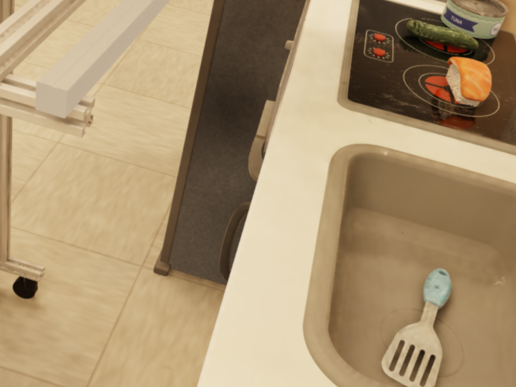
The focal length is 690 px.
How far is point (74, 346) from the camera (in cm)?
117.0
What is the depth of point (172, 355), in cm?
119.1
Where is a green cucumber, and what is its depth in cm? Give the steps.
Pixel: (440, 36)
Opposite edges: (406, 26), (478, 44)
Span in the image = sqrt((478 - 406)**2 + (44 - 26)**2) = 74 px
True span ~ 7.7 cm
Depth = focal length * true span / span in the image = 690 * 7.7 / 74 = 71.8 cm
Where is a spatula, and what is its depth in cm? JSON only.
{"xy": [438, 287], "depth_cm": 51.5}
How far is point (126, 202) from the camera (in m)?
1.493
